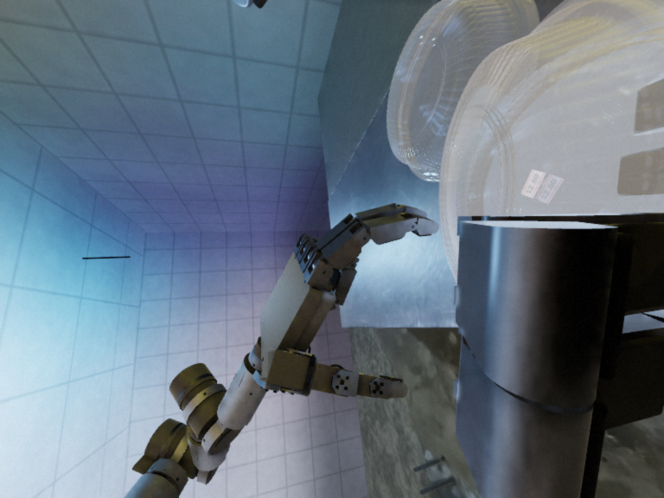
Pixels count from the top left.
### I need to know: is point (342, 381) over 50 cm from the camera?
No.

### I need to know: is point (327, 102) over 80 cm from the camera?
Yes.

### I need to know: is point (181, 488) over 30 cm from the camera?
Yes.

### I need to know: is point (436, 306) over 20 cm from the camera?
Yes.

### I need to know: is point (394, 17) over 30 cm from the camera?
Yes.

### I need to know: is point (231, 386) over 15 cm from the camera?
Yes.

